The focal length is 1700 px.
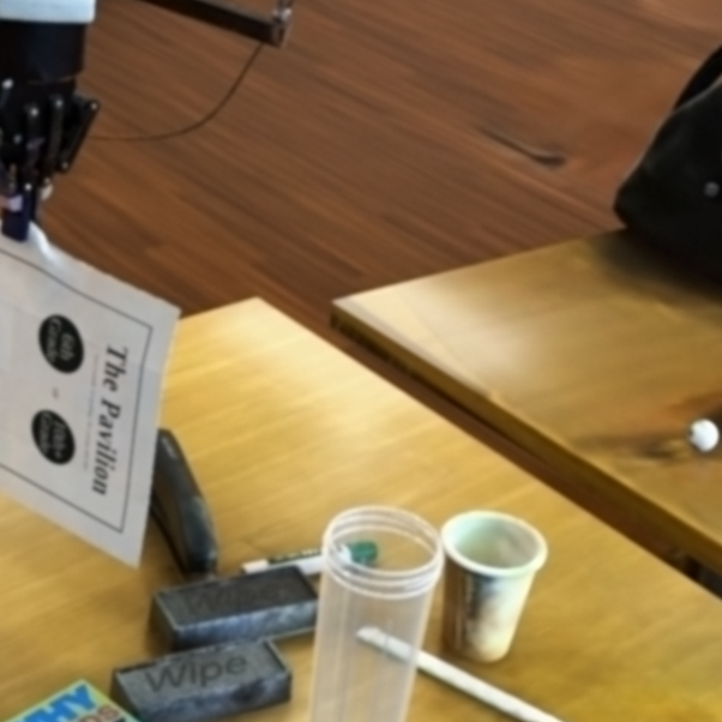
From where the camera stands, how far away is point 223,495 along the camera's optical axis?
4.825 ft

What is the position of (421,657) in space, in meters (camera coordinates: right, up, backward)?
(0.046, -0.227, -1.300)

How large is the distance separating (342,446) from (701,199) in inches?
22.40

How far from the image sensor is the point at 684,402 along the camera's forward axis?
5.554ft

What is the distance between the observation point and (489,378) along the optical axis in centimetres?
168.8

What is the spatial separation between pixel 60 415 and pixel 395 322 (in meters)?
0.590

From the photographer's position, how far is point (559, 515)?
1.511 m

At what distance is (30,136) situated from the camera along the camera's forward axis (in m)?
1.152

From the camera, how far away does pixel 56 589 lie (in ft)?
4.351

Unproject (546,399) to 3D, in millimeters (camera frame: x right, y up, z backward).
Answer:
(178, -38, -1664)

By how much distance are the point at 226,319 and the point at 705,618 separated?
0.601 metres

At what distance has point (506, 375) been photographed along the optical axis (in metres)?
1.696

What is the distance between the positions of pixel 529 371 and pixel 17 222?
669 mm

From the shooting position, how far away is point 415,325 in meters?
1.767
